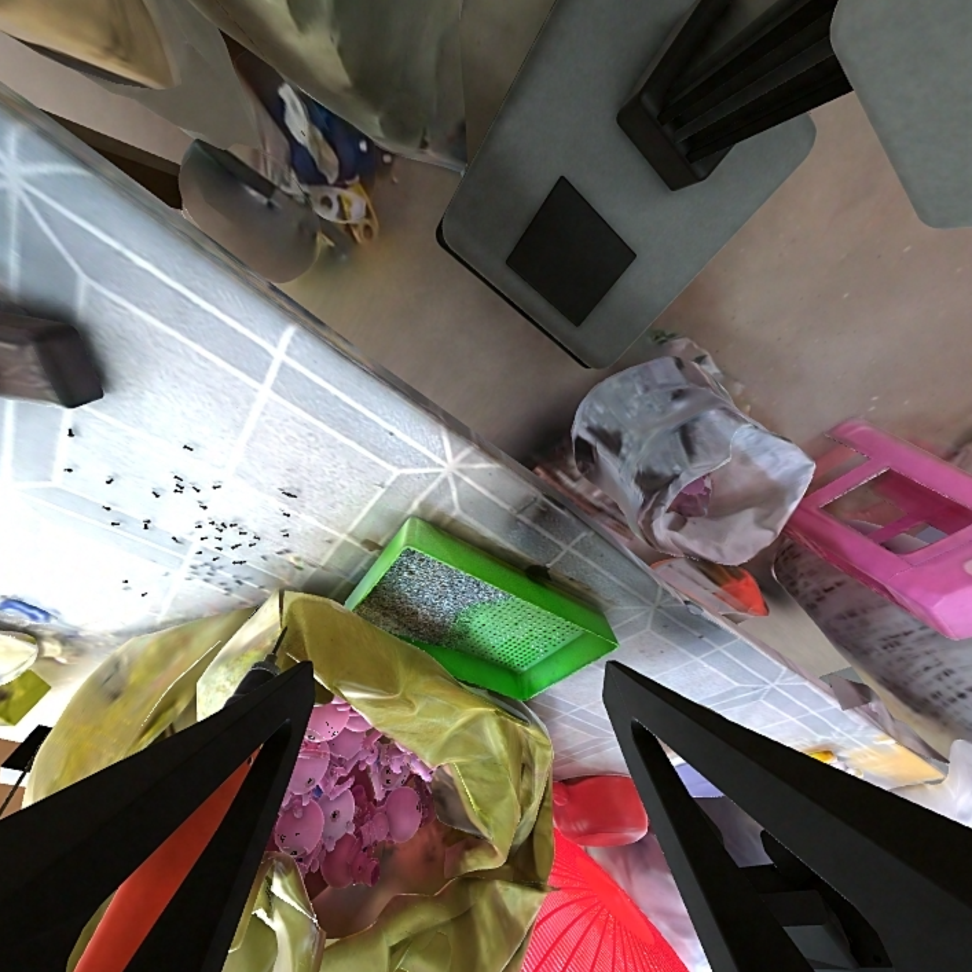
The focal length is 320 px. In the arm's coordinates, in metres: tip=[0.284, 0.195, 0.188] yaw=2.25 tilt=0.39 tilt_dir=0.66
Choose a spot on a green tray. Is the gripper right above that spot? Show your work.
Green tray: pixel (549, 622)
Where the gripper would land: (453, 440)
Error right in the picture ≈ 0.105 m
Error up in the picture ≈ -0.208 m
Picture right, in the arm's axes = (cos(yaw), sin(yaw)) = (cos(2.25), sin(2.25)) = (-0.628, 0.778)
Picture up, in the arm's axes = (-sin(yaw), cos(yaw)) = (-0.778, -0.628)
Move = error right · picture right + error up · picture up = 0.105 · (-0.628, 0.778) + (-0.208) · (-0.778, -0.628) = (0.096, 0.212) m
New position = tip + move = (0.284, 0.195) + (0.096, 0.212) = (0.380, 0.407) m
Distance to move = √(0.096² + 0.212²) = 0.233 m
Lined up (within 0.02 m)? 0.233 ≥ 0.02, so no
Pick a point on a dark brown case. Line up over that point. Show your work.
Dark brown case: pixel (30, 355)
Where the gripper would land: (453, 440)
Error right in the picture ≈ -0.237 m
Error up in the picture ≈ 0.064 m
Picture right, in the arm's axes = (cos(yaw), sin(yaw)) = (cos(2.25), sin(2.25)) = (-0.628, 0.778)
Picture up, in the arm's axes = (-sin(yaw), cos(yaw)) = (-0.778, -0.628)
Move = error right · picture right + error up · picture up = -0.237 · (-0.628, 0.778) + 0.064 · (-0.778, -0.628) = (0.099, -0.225) m
New position = tip + move = (0.284, 0.195) + (0.099, -0.225) = (0.383, -0.030) m
Distance to move = √(0.099² + (-0.225)²) = 0.246 m
Lined up already (within 0.02 m)? 0.246 ≥ 0.02, so no
